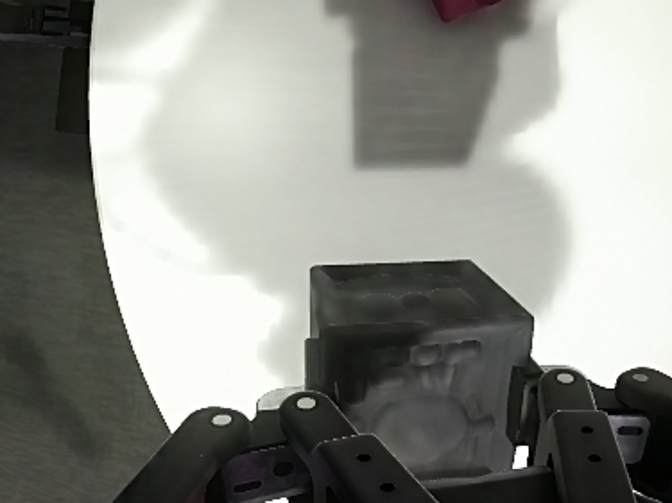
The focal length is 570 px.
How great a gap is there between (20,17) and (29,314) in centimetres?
95.2

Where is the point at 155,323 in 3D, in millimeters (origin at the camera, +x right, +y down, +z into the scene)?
(-93, 38, 282)

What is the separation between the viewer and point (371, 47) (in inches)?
10.04

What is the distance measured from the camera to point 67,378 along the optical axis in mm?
1091

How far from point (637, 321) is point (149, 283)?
280mm

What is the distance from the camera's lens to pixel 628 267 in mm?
302

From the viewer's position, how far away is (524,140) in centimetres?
27.5

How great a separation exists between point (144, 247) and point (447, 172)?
154 millimetres

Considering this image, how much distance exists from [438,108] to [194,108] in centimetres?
11.6

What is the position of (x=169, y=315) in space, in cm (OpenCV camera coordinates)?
(-8.5, 3.4, 28.2)

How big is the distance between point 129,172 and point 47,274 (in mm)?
899

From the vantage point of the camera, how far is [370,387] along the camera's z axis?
5.56 inches

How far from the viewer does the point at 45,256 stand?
3.322ft

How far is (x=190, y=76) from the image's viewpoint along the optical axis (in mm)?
250

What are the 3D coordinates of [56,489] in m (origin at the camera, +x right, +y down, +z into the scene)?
(-0.654, 0.587, 1.173)

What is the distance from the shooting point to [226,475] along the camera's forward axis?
112mm

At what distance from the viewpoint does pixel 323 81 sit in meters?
0.257
